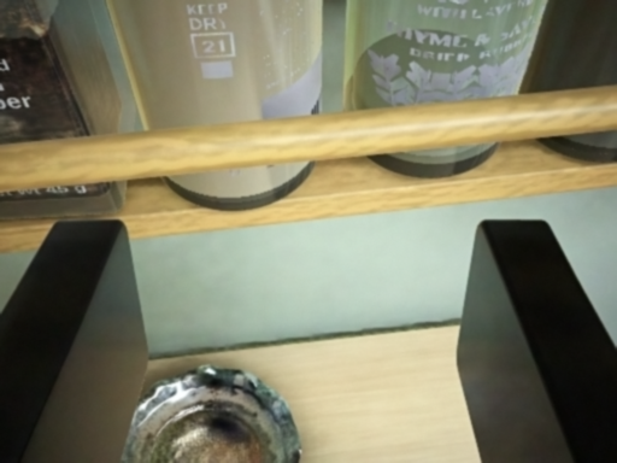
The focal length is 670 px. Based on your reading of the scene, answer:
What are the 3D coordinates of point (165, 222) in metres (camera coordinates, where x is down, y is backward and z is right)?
(-0.002, -0.183, -0.039)

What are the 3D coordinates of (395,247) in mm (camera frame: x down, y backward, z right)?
(8, -330, 43)

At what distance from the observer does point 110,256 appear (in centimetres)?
6.6

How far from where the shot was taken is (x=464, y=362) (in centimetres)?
7.7

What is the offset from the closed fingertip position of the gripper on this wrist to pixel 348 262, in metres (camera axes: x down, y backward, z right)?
(0.009, -0.258, 0.021)

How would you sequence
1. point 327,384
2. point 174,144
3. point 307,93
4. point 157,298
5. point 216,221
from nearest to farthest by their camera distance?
point 174,144, point 307,93, point 216,221, point 157,298, point 327,384

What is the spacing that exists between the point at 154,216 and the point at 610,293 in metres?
0.316

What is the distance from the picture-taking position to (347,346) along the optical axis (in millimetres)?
380

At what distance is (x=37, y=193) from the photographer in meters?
0.168

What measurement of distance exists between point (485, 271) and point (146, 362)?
41 millimetres

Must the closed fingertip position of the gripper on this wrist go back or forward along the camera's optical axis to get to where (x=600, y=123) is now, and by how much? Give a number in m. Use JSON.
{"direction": "forward", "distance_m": 0.065}

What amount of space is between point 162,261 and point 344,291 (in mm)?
100

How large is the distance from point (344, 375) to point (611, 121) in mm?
253

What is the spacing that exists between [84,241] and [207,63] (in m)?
0.077

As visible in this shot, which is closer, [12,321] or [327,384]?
[12,321]

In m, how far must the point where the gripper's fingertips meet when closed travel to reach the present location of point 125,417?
0.024

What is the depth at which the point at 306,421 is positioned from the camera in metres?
0.354

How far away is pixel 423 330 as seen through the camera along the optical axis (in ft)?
1.265

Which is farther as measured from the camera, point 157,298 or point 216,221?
point 157,298

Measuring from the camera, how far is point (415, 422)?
13.93 inches

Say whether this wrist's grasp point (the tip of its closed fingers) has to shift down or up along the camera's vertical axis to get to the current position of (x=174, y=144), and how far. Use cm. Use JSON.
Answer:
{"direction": "up", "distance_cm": 2.4}

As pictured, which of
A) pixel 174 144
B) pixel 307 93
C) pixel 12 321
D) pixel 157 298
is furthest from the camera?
pixel 157 298

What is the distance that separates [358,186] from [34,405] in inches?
5.59

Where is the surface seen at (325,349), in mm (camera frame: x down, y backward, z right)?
(66, -379, 10)

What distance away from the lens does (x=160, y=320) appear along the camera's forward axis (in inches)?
14.10

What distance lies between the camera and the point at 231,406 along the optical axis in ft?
1.119

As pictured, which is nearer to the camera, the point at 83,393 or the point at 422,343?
the point at 83,393
